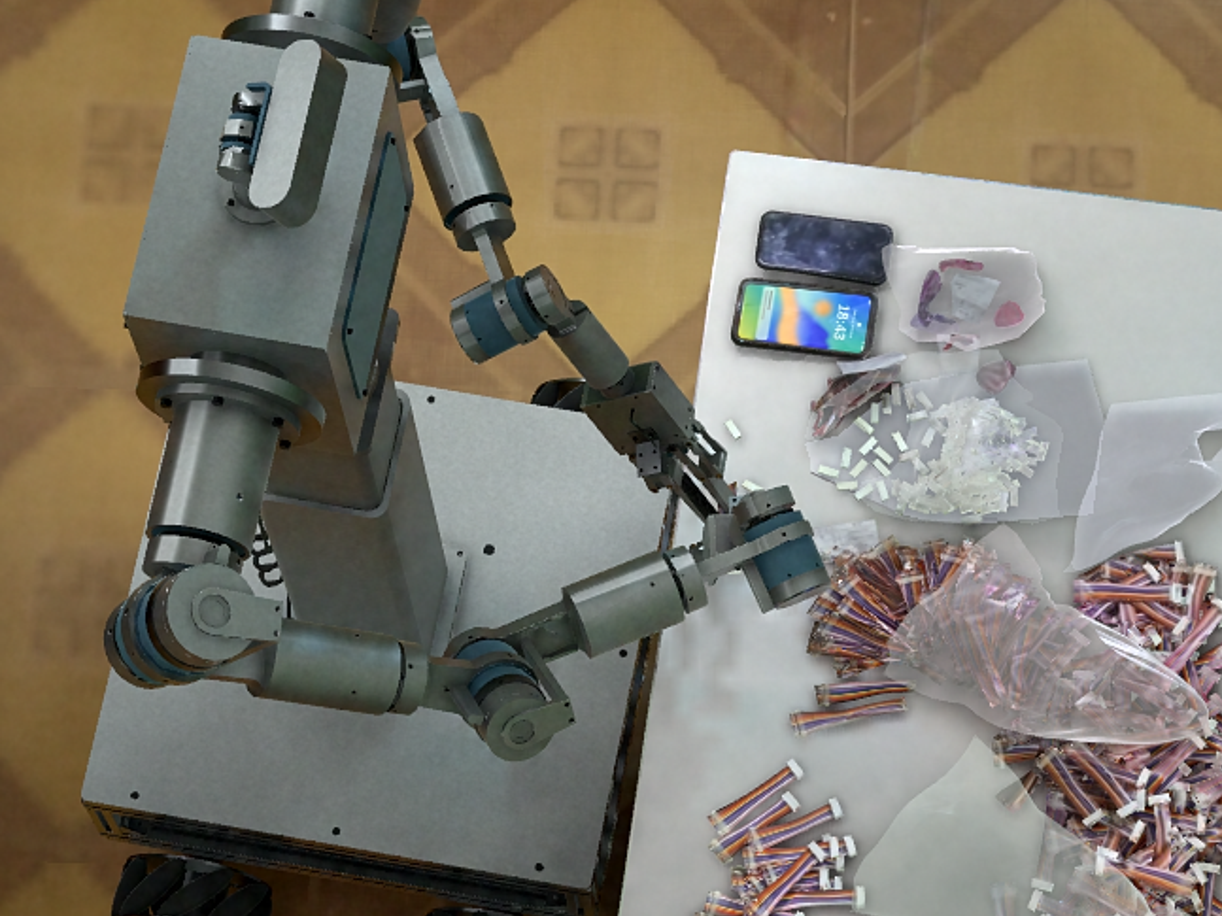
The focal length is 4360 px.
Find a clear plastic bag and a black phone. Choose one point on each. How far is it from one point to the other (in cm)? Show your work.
Clear plastic bag: pixel (949, 843), depth ~ 431.9 cm
Black phone: pixel (786, 231), depth ~ 459.4 cm
Difference in the image plane ~ 64.4 cm
Depth difference = 459.4 - 431.9 = 27.5 cm
Total distance = sqrt(difference in the image plane**2 + depth difference**2) = sqrt(64.4**2 + 27.5**2) = 70.0 cm
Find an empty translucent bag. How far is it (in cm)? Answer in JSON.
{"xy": [1134, 452], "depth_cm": 449.8}
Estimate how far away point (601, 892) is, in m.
4.999
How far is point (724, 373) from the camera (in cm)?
455.3
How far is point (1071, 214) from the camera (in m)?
4.607
